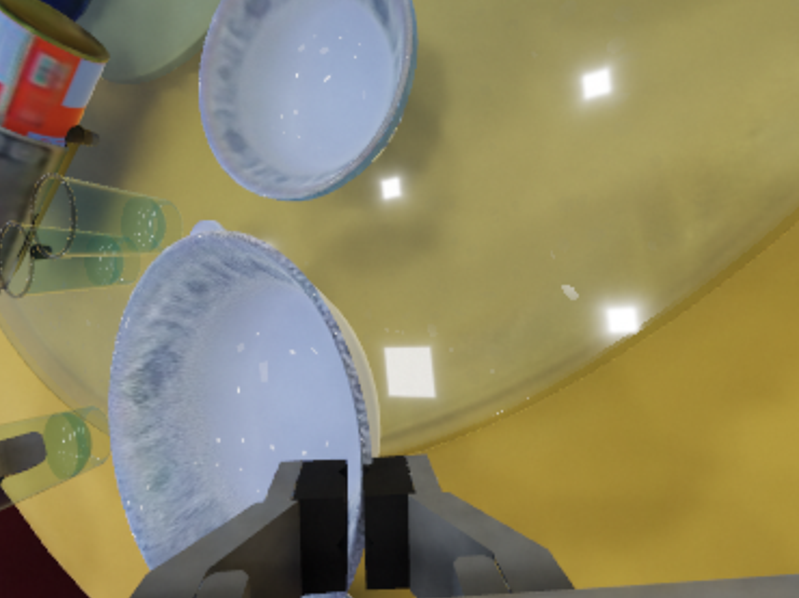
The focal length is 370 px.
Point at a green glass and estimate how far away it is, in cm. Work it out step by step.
Location: (83, 232)
Opposite edges: (106, 186), (106, 256)
Span in the image = 256 - 186 = 70 px
True span ≈ 4.4 cm
Distance = focal length * true span / span in the image = 370 * 4.4 / 70 = 23.3 cm
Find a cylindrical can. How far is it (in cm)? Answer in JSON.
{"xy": [29, 61], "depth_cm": 24.7}
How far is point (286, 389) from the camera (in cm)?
14.8
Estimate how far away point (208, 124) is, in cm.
18.9
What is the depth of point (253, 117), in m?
0.203
